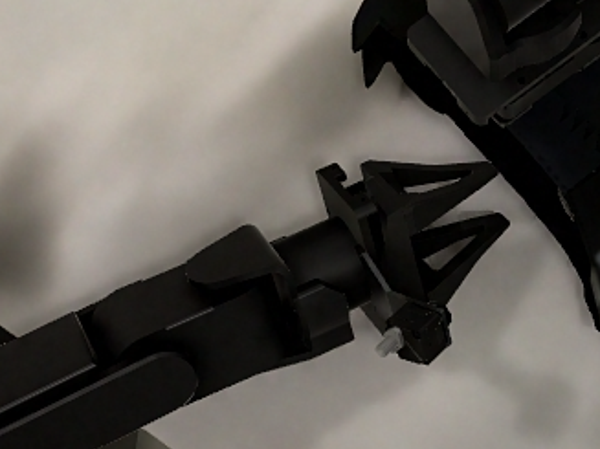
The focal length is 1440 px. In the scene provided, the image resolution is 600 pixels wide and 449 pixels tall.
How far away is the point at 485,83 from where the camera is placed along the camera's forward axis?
748 mm

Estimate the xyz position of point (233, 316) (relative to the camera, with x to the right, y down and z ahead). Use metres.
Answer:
(-0.038, 0.053, 0.833)

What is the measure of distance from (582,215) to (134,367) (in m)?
0.27

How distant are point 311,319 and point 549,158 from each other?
167 millimetres

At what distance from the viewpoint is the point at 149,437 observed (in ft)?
5.66

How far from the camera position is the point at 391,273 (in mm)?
857

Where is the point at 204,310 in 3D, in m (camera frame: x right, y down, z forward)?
(-0.055, 0.049, 0.826)

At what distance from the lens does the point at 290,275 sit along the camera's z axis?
83.5 cm

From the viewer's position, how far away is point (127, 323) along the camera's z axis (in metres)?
0.83

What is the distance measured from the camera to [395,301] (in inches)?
32.32

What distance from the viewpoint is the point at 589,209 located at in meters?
0.84

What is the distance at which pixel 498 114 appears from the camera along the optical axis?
773 mm

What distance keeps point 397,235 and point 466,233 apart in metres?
0.08

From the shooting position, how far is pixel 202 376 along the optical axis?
0.84 meters

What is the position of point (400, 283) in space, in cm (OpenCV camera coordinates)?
(6.0, 3.5, 86.2)
